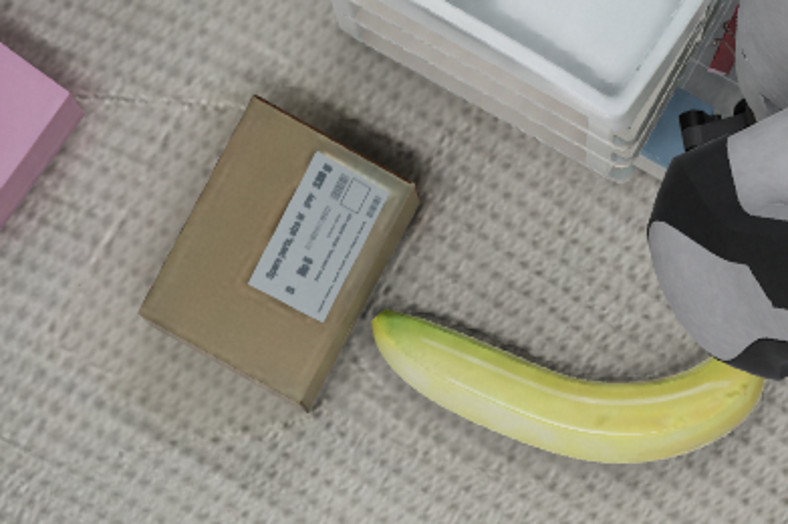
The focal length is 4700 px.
Query: How wide is the brown cardboard box near (x=301, y=206), so I know how far to open the claw? Use m. Number only.
Result: 0.09
Query: What is the depth value of the brown cardboard box near (x=301, y=206)? Use m. Number only.
Result: 2.17
Query: What's the camera's distance to the yellow banana near (x=520, y=387)? Use m. Number only.
Result: 2.19
